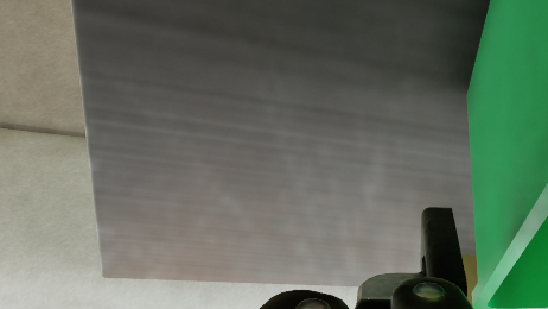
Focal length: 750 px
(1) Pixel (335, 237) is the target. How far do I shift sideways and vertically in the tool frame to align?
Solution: Left: 6.2 cm and down: 10.4 cm
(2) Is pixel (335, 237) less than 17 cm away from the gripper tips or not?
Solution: No
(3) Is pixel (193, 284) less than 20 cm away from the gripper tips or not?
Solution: No
